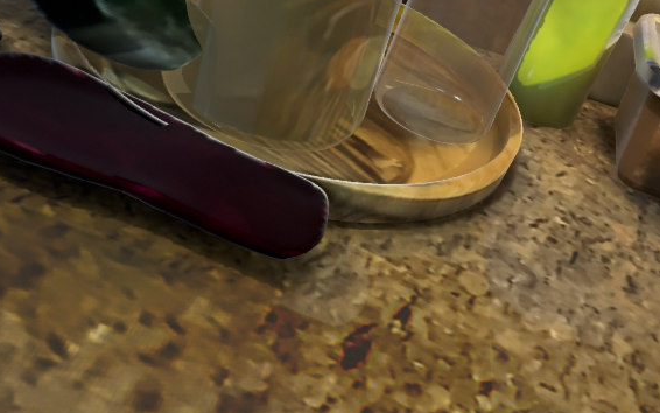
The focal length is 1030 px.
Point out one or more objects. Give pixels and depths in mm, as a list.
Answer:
- clear jar (435, 85): 556 mm

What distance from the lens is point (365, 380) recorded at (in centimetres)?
41.1

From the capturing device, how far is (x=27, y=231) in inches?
16.86

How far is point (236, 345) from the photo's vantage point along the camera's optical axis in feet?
1.334

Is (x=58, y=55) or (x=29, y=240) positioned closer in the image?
(x=29, y=240)

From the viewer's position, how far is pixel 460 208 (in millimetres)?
529

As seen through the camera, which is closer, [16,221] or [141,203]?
[16,221]

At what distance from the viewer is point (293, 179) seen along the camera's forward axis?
47.2 centimetres

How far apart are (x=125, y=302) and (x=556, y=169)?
0.299 metres

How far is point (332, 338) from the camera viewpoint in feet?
1.399

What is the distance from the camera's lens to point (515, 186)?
57.8 cm

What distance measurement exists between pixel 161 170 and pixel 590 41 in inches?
11.55

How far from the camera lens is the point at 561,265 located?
523 millimetres

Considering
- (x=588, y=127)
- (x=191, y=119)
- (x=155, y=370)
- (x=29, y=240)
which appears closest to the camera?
(x=155, y=370)

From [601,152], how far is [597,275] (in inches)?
5.60

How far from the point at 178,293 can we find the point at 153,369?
4.7 centimetres

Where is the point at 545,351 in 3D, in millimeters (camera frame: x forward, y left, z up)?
(460, -96, -65)

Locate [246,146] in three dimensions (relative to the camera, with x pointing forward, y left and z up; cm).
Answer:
(51.5, 4.2, 3.0)
